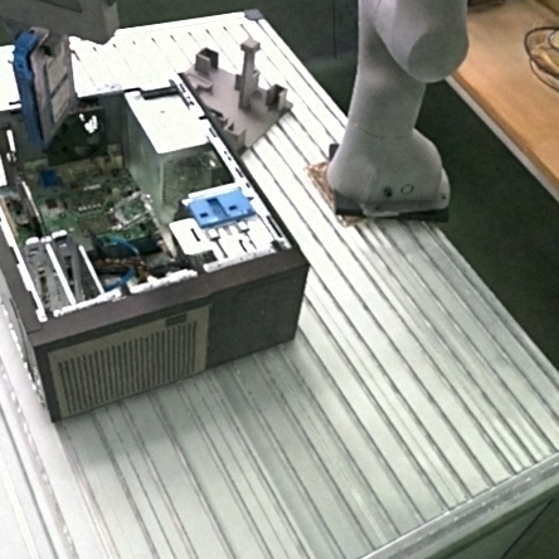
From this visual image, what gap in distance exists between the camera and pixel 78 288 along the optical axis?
111.5 centimetres

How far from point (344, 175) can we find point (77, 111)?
17.20 inches

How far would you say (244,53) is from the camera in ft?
4.599

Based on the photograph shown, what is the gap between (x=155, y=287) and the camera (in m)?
0.980

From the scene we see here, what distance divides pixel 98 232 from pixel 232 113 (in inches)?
15.55

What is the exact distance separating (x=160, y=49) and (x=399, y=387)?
89.7cm

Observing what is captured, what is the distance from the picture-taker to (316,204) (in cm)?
137.2

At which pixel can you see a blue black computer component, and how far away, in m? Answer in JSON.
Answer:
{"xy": [48, 82], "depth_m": 1.019}

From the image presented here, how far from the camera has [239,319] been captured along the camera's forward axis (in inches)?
41.24

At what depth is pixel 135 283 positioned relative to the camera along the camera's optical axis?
1.190 metres

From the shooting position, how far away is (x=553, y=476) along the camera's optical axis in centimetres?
105.2

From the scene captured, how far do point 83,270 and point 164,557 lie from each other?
388 mm

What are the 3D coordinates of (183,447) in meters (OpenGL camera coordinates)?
(-0.125, -0.221, -1.027)

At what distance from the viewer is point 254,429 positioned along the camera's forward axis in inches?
41.51

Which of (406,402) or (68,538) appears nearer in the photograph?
(68,538)

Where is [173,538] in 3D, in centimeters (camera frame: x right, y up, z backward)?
(-12.8, -31.4, -94.7)

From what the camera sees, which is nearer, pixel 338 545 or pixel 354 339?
pixel 338 545
